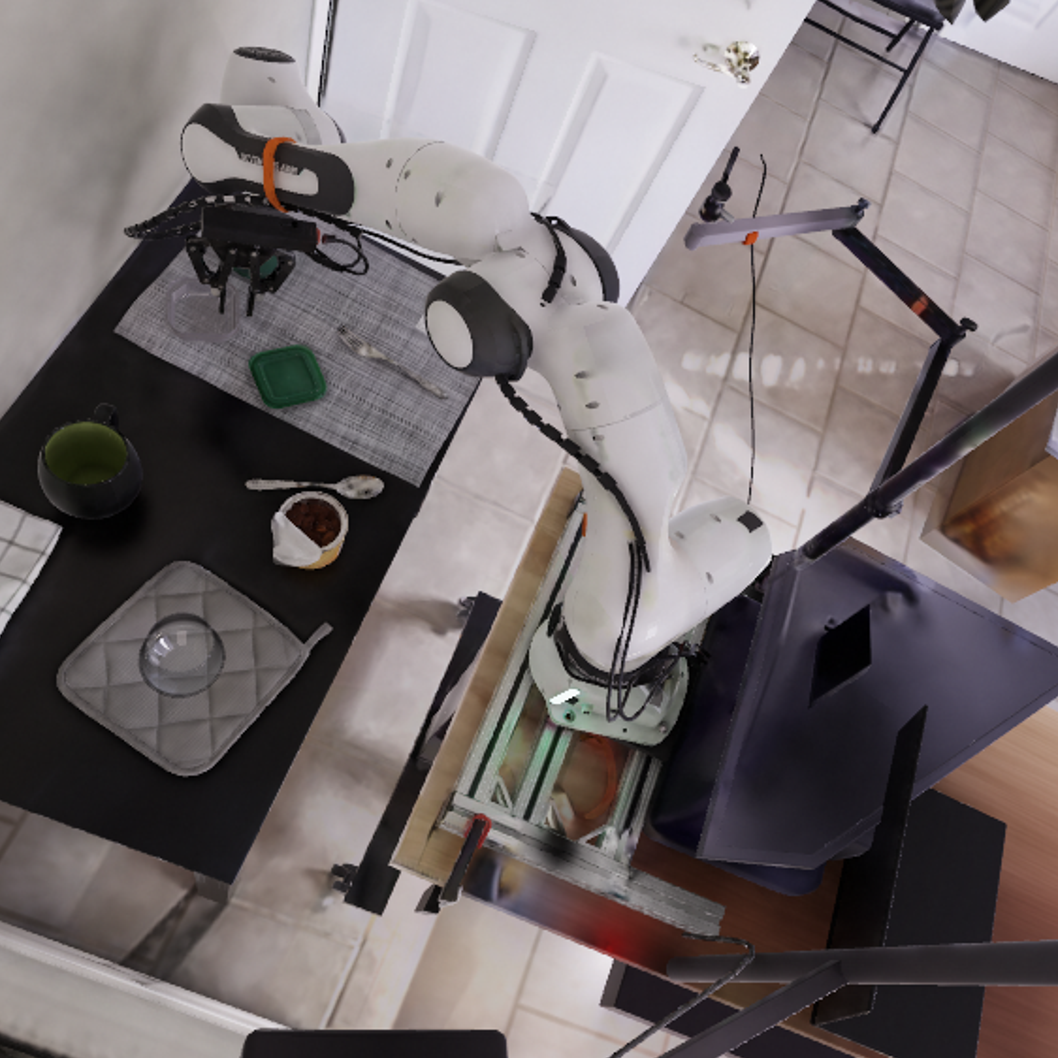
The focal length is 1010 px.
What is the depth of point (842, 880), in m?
1.425
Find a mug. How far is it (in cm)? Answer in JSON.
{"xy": [70, 477], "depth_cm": 124.9}
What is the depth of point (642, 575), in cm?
100.1
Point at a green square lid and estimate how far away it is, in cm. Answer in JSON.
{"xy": [273, 377], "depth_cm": 140.1}
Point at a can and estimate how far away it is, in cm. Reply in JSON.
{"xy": [296, 546], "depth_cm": 125.5}
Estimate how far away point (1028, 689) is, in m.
1.502
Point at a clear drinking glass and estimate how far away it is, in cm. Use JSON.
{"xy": [179, 637], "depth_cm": 120.3}
